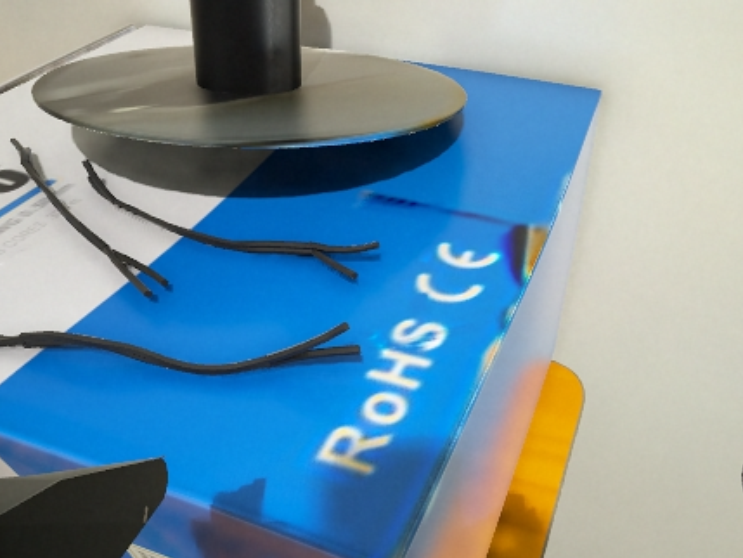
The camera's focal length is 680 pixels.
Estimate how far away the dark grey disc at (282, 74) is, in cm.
39.7
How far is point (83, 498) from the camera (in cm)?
9.4
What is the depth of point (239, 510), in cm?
21.2
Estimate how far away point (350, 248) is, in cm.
30.1
